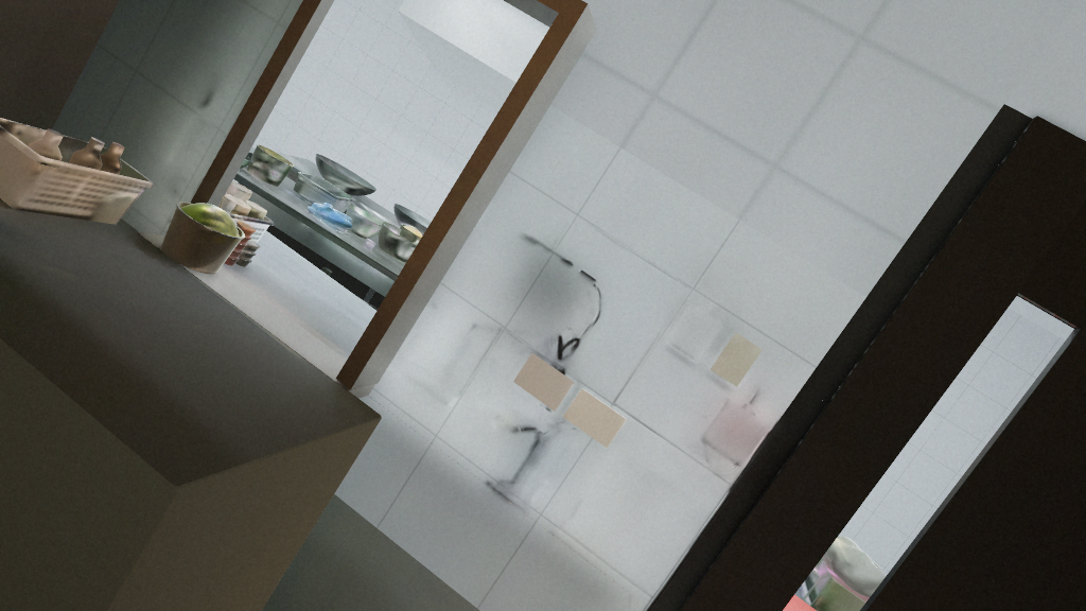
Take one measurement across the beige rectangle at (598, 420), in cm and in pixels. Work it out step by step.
True size ≈ 12.0 cm
Edge pixels: (571, 402), (617, 433)
Size in the image = √((617 - 571)² + (433 - 402)²) = 55 px
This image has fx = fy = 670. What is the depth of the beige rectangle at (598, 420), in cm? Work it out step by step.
Distance = focal length × true size / size in the image = 670 × 12.0 / 55 = 146.2 cm
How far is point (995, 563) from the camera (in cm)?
128.5
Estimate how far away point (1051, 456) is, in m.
1.265
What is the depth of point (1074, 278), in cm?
125.8
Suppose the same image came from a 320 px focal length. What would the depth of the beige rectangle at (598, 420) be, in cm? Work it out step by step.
Distance = focal length × true size / size in the image = 320 × 12.0 / 55 = 69.8 cm
